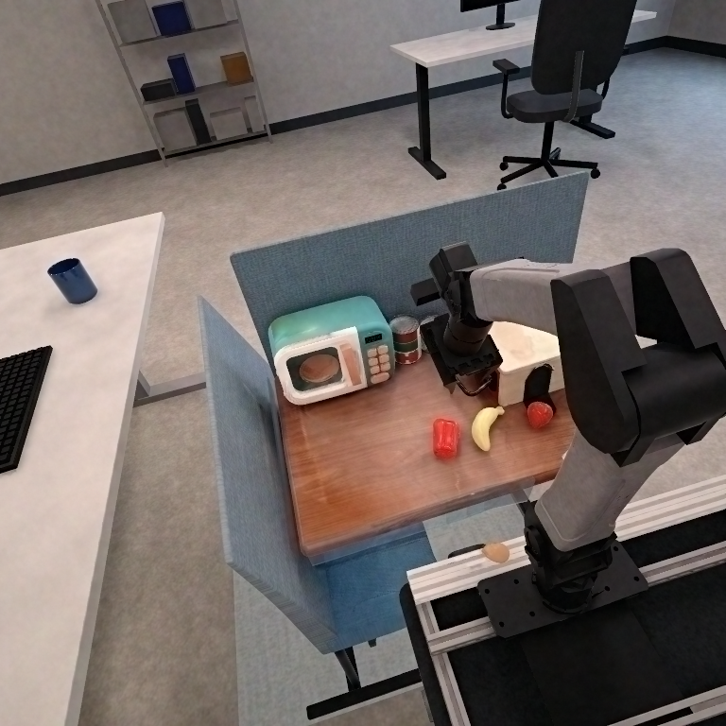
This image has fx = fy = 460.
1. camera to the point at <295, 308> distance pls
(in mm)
~891 millimeters
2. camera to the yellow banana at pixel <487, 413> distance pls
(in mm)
~794 millimeters
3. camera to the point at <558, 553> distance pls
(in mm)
~478 millimeters
